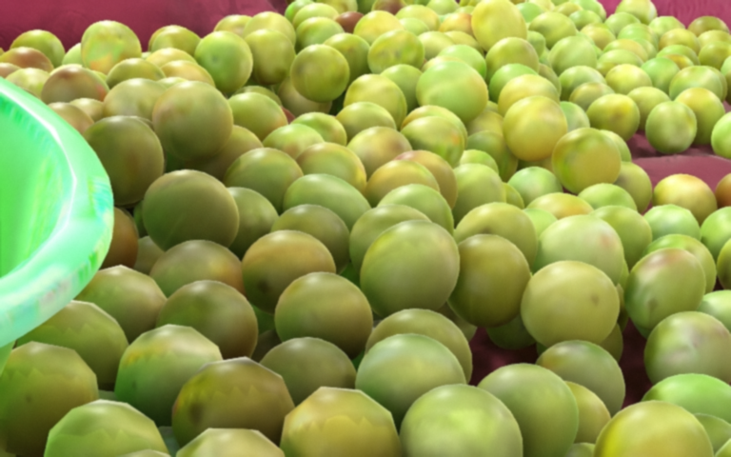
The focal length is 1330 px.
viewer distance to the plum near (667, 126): 80.1 cm.
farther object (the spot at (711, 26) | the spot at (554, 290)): The spot at (711, 26).
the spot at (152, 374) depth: 39.6 cm.
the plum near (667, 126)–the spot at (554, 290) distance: 36.3 cm.
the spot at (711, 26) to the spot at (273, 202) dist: 64.5 cm.
